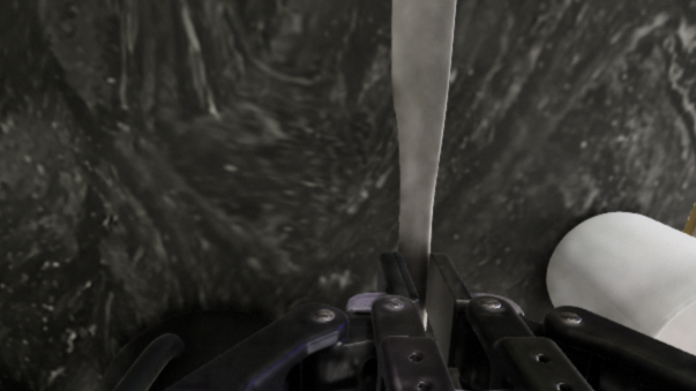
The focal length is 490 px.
1. From the camera's point of view, which is nearer: the silver butter knife at pixel <426, 61> or the surface at <496, 134>?
the silver butter knife at pixel <426, 61>
2. From the camera's point of view, which is nearer: the surface at <329, 46> or the surface at <529, 287>?
the surface at <329, 46>
3. From the camera's point of view, which is nearer: the surface at <156, 190> or the surface at <416, 230>?
the surface at <416, 230>
4. From the camera's point of view, which is nearer: the surface at <384, 346> or the surface at <290, 10>?
the surface at <384, 346>
